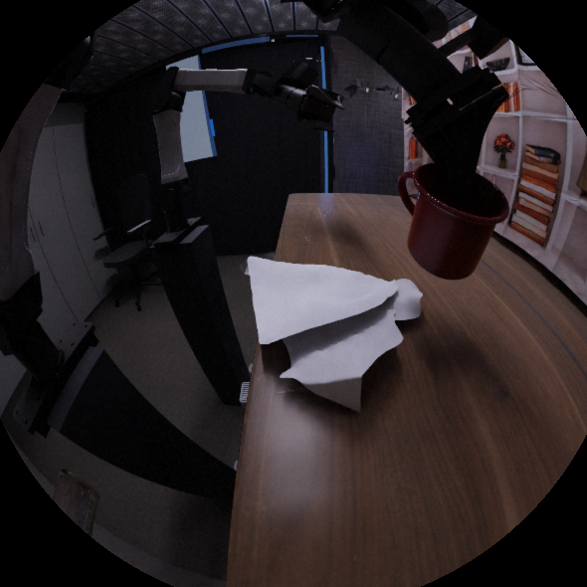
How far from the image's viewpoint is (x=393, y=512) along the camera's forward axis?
0.093m

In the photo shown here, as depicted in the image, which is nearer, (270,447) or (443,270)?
(270,447)

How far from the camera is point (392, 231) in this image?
1.697 ft

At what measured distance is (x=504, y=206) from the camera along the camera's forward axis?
0.116 m

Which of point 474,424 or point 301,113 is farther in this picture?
point 301,113

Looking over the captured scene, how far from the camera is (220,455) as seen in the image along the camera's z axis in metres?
0.804

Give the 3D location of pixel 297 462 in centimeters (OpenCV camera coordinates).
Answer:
(0.3, 12.9, 13.8)

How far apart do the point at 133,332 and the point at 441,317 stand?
192.8 centimetres

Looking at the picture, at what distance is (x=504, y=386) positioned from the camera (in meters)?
0.152

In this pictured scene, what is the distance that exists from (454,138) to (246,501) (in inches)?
13.19

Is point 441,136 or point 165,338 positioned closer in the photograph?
point 441,136

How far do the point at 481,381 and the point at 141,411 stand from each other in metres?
0.487

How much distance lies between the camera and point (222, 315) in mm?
753

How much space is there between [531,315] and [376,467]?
0.366m

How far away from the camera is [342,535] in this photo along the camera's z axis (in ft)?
0.279

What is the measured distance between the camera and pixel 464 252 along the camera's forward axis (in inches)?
5.75

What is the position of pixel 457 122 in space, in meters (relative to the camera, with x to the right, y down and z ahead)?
(0.140, -0.144, 0.114)
